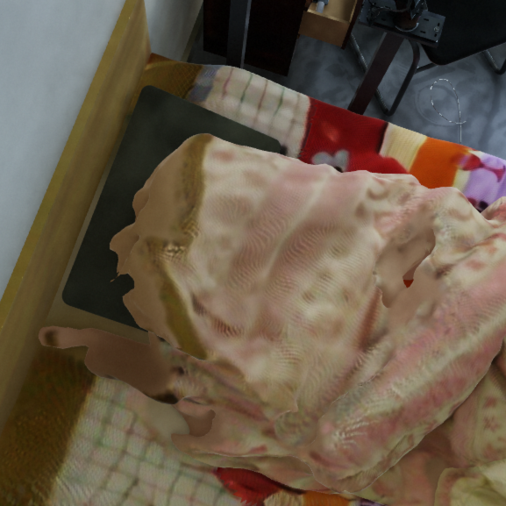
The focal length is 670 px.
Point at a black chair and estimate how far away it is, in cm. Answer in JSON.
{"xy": [479, 17], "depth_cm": 223.2}
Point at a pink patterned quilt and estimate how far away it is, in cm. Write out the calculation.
Position in the image: (285, 322)
Opposite edges: (313, 491), (394, 173)
Apparent size = √((394 - 313)² + (491 - 173)²) = 328 px
Real size ≈ 79.7 cm
Distance = focal length · real size / apparent size = 670 · 79.7 / 328 = 162.8 cm
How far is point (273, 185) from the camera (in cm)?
153.1
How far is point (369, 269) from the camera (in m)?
1.580
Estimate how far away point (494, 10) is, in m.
2.242
